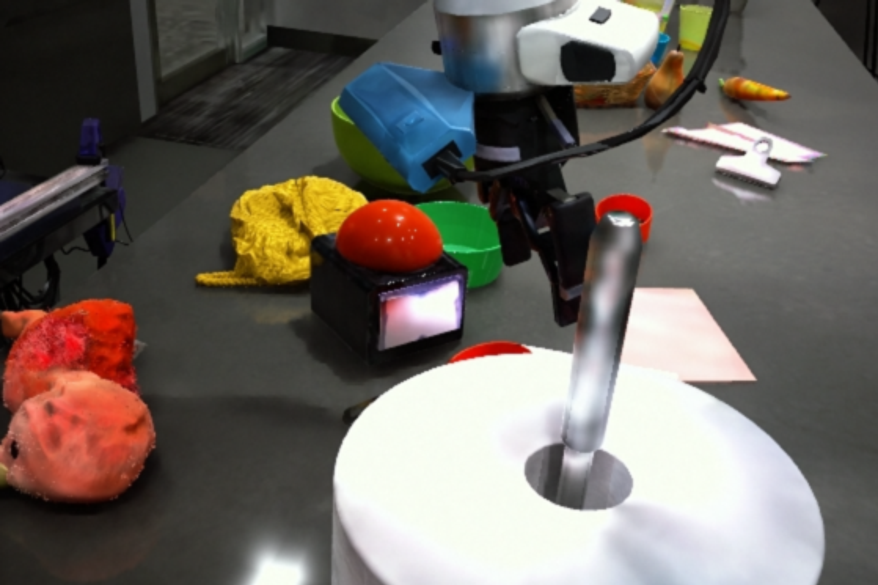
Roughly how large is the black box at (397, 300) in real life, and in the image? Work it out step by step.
Real size ≈ 12.9 cm
Opposite edges: (341, 224), (432, 347)
Apparent size = √((432 − 341)² + (347 − 224)²) = 153 px
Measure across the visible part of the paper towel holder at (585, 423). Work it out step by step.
Real size ≈ 1.6 cm
Opposite edges: (571, 355), (620, 364)
Apparent size = √((620 − 571)² + (364 − 355)²) = 50 px
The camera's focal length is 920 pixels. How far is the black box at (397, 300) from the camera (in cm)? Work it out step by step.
Depth = focal length × real size / apparent size = 920 × 12.9 / 153 = 77.6 cm
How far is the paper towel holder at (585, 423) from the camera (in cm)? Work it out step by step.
Depth = focal length × real size / apparent size = 920 × 1.6 / 50 = 29.4 cm
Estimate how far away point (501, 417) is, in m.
0.351
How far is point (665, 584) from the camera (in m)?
0.281
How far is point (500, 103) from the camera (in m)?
0.553
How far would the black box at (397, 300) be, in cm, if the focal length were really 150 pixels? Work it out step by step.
Depth = focal length × real size / apparent size = 150 × 12.9 / 153 = 12.6 cm
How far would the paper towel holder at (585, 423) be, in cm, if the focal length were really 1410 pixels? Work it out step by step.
Depth = focal length × real size / apparent size = 1410 × 1.6 / 50 = 45.1 cm
